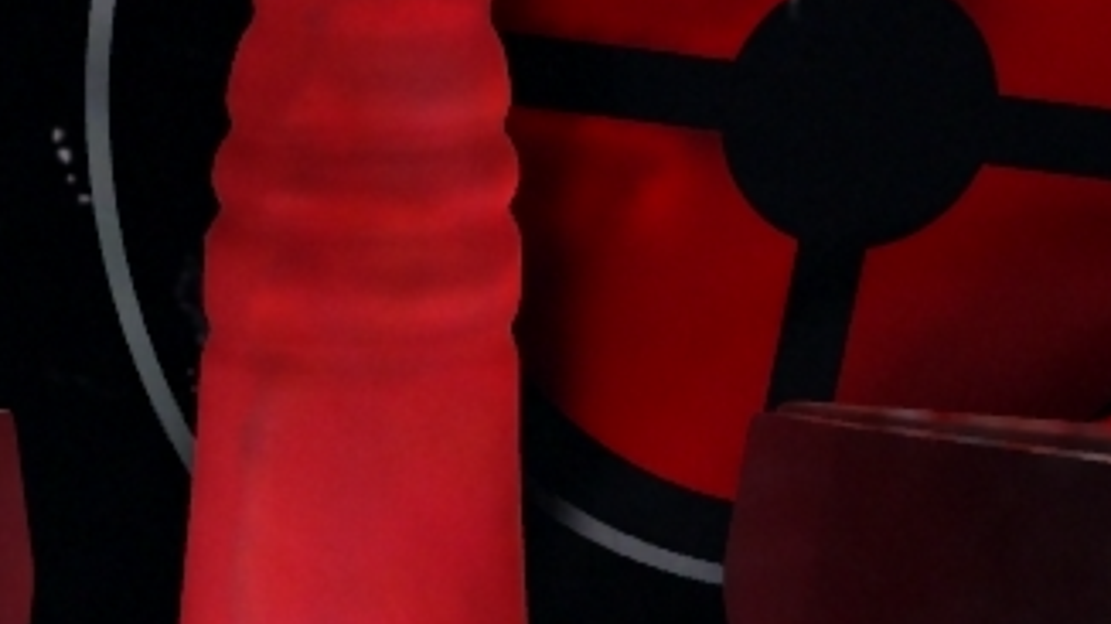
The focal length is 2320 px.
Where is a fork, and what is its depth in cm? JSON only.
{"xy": [352, 97], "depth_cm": 12.6}
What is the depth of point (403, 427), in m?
0.13
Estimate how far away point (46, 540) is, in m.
0.14
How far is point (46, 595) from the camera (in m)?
0.15
